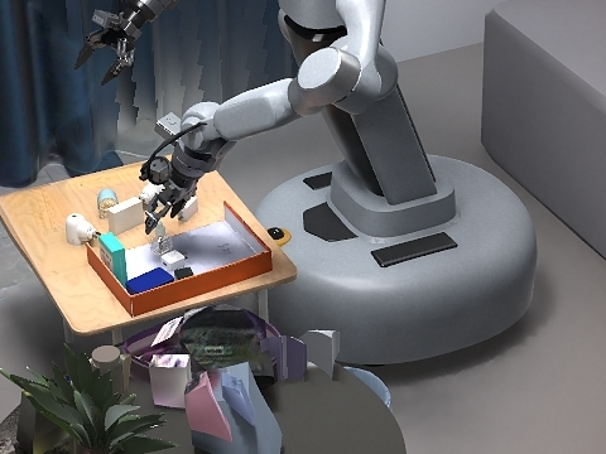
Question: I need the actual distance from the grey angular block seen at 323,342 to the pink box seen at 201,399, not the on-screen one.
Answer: approx. 0.36m

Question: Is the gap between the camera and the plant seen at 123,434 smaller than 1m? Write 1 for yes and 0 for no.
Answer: 0

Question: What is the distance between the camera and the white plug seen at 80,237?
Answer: approx. 3.69m

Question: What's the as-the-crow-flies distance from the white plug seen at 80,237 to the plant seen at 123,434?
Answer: approx. 0.94m

